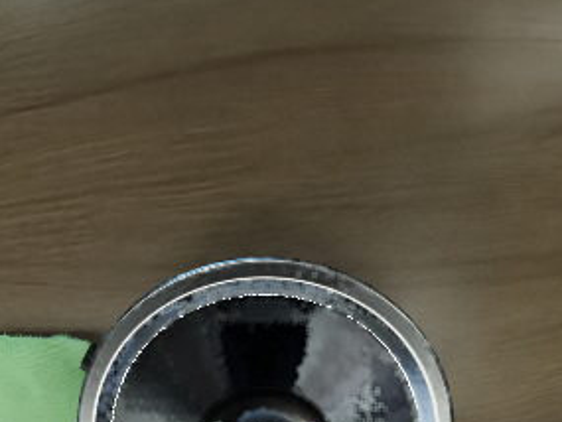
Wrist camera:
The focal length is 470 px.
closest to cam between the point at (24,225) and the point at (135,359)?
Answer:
the point at (135,359)
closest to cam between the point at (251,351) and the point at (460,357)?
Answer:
the point at (251,351)
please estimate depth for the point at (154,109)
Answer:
157 millimeters
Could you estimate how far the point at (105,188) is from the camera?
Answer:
156 millimeters
